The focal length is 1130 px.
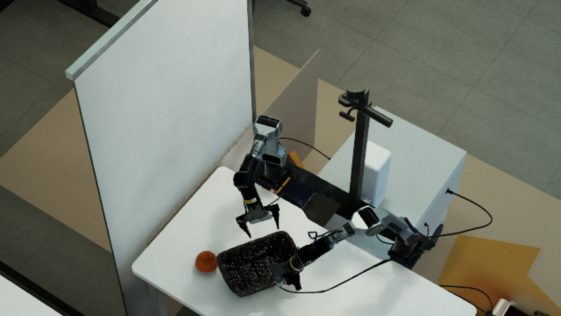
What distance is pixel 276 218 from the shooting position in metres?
4.106

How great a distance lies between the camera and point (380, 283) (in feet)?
14.130

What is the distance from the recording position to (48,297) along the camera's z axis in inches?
199.42

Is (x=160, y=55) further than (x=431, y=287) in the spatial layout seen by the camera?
No

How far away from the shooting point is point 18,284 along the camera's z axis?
16.909ft

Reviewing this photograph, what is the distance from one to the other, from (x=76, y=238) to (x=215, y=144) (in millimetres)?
1059

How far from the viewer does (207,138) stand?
4540 mm

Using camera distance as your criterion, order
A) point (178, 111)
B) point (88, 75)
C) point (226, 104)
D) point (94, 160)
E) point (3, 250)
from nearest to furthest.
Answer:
point (88, 75)
point (94, 160)
point (178, 111)
point (226, 104)
point (3, 250)

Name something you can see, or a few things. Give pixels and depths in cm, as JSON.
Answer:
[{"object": "orange", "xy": [202, 259], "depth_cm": 429.7}]

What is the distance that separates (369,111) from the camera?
4.022m

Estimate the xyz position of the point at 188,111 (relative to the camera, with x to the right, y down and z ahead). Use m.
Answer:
(-0.348, -0.175, 4.295)

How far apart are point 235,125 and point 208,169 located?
0.216m

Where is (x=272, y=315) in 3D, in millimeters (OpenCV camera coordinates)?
(-31, 586, 4219)

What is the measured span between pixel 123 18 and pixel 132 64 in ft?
0.640

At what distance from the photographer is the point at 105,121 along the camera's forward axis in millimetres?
3798

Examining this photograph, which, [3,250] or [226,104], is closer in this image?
[226,104]

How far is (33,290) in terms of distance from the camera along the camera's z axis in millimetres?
5120

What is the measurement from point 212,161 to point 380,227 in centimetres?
95.7
